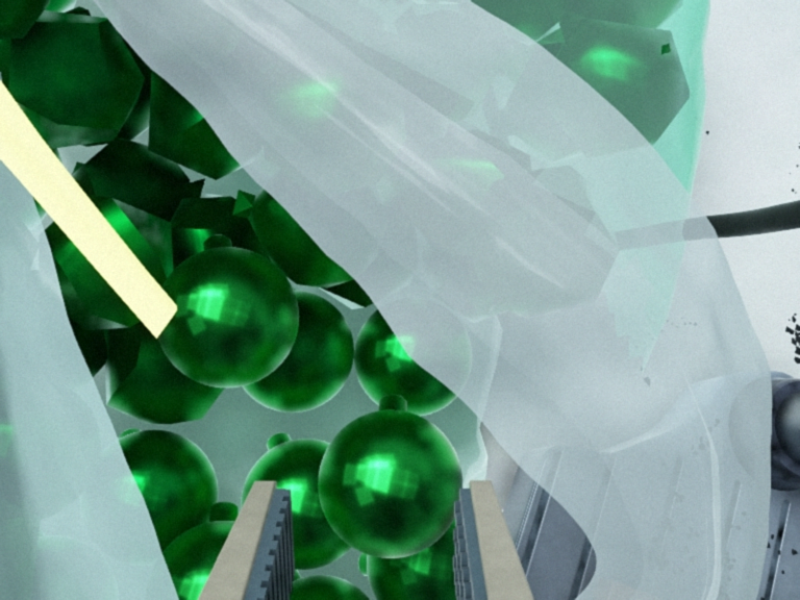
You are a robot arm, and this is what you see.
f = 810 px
The forward offset of the green bauble at (386, 477) from the gripper's fingertips along the gripper's axis is 38 millimeters.
The forward offset of point (167, 509) from the gripper's fingertips along the gripper's axis is 54 millimeters.
Taken left-right from the claw, the green bauble at (386, 477) is located 2 millimeters to the right.
The side-to-side move that centers the gripper on point (306, 504) is 21 millimeters to the left.
Ignoring sideways offset, point (386, 361) is ahead of the fingertips along the gripper's axis by 91 millimeters.
Measured sideways from the fingers, the position of point (167, 509) is 58 millimeters to the left.
The forward distance from the fingertips along the approach axis to point (306, 504) is 61 millimeters.
